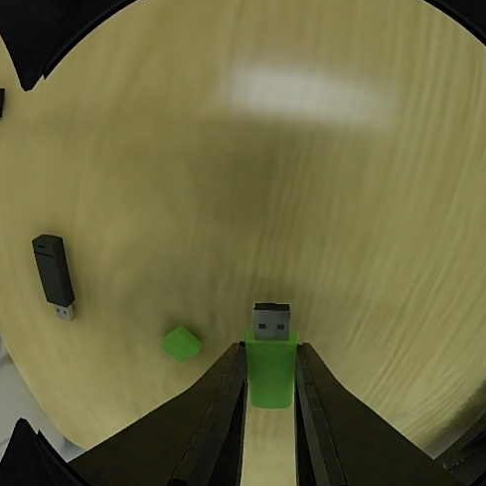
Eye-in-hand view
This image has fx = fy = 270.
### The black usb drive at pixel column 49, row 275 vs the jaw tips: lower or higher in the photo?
higher

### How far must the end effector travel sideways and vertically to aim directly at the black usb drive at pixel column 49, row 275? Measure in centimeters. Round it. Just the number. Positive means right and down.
[-12, -2]

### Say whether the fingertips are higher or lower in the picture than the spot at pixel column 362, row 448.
higher

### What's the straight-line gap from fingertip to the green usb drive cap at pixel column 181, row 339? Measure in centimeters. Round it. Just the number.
5

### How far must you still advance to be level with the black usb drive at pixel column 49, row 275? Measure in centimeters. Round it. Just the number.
2

